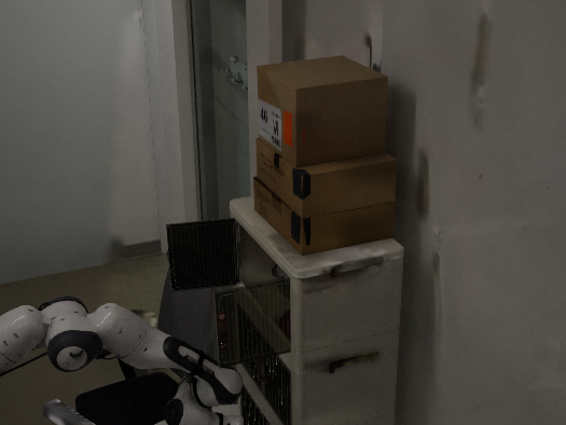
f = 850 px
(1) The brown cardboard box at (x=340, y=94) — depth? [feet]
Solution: 6.4 ft
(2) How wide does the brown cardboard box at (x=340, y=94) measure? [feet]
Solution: 1.1 ft
